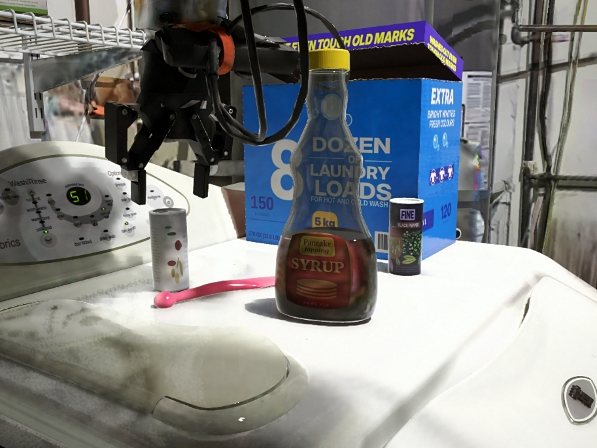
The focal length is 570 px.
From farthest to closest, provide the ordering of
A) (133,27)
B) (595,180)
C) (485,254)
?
(595,180) > (133,27) > (485,254)

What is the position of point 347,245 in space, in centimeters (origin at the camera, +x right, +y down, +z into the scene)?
(4.4, 1.9, 51.3)

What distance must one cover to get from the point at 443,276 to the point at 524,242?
1.473 metres

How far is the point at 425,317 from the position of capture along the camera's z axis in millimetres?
550

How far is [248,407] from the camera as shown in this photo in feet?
1.171

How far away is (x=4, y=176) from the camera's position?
64.9 cm

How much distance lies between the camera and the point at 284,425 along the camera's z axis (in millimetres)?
352

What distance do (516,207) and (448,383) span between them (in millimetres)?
1727

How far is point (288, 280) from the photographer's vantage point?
0.535 metres

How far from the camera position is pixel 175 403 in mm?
360

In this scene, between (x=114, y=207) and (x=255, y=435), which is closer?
(x=255, y=435)

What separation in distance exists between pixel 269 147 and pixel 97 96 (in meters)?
0.479

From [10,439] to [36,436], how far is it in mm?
15

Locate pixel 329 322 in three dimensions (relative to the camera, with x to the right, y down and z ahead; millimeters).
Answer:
(29, 92, 535)

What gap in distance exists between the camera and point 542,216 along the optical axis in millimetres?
2017

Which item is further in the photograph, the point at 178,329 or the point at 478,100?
the point at 478,100

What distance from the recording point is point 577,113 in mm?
1915
